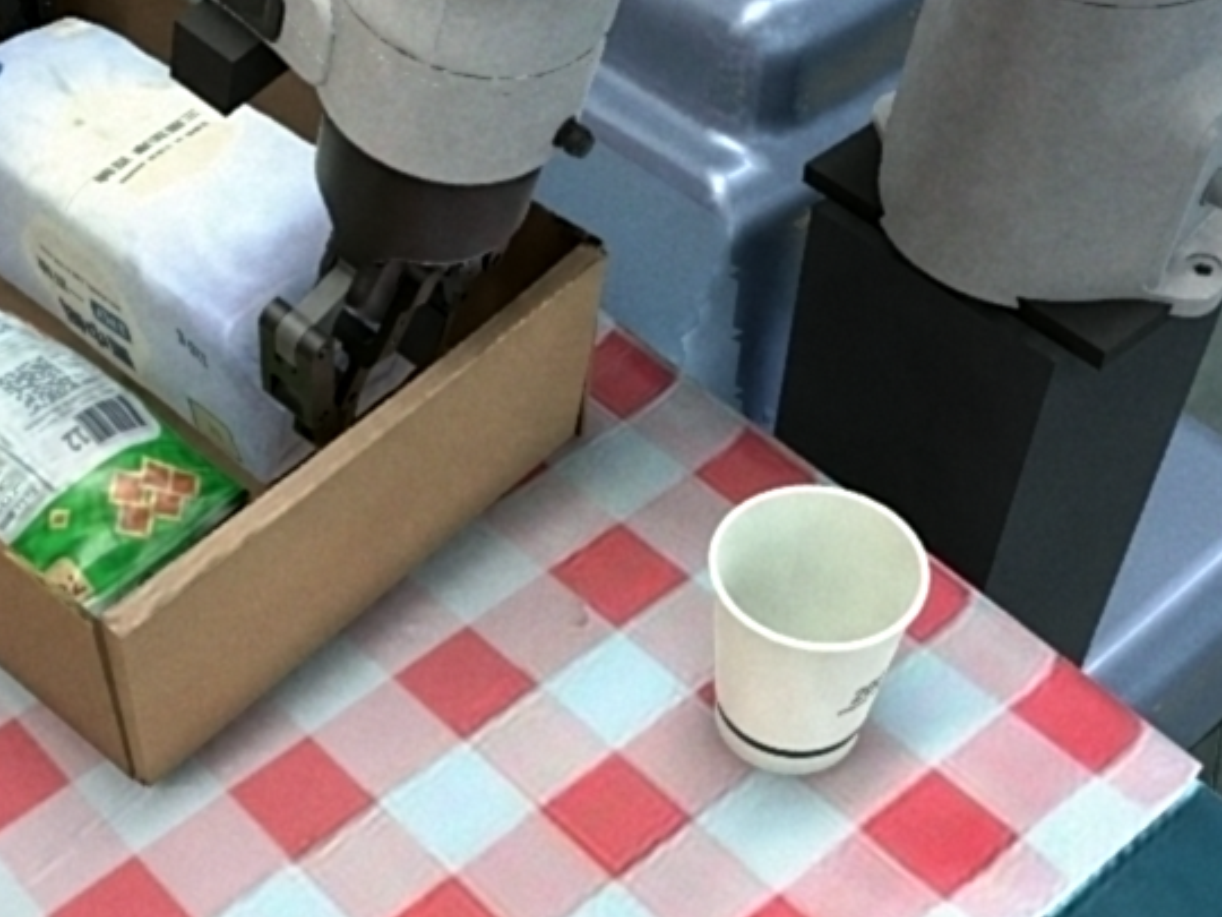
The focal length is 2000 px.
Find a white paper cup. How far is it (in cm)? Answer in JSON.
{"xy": [820, 549], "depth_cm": 71.4}
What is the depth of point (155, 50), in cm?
90.6
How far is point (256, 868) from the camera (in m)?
0.71
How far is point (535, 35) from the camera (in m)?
0.57
